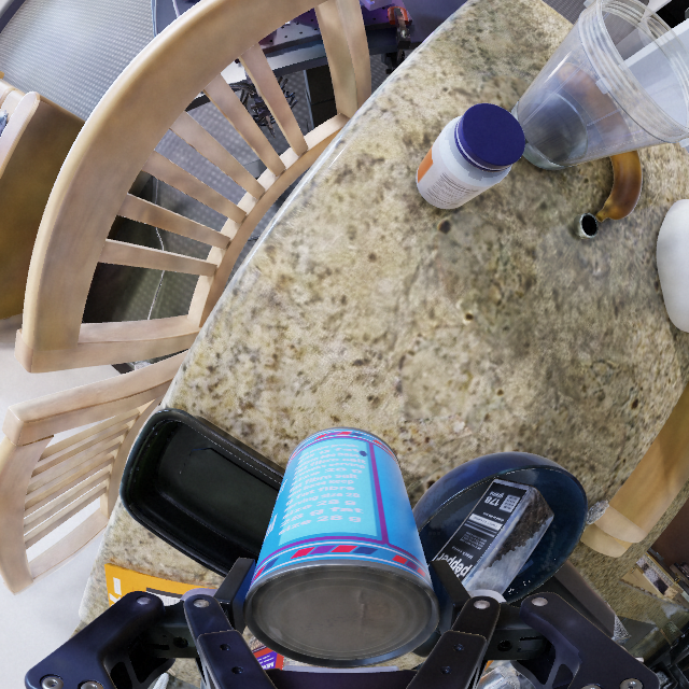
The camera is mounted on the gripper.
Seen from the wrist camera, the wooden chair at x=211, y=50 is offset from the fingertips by 11 cm left.
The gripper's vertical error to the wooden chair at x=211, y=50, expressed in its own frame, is 35 cm up.
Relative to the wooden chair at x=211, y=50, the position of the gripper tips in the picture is lower.
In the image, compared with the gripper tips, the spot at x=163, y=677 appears lower.
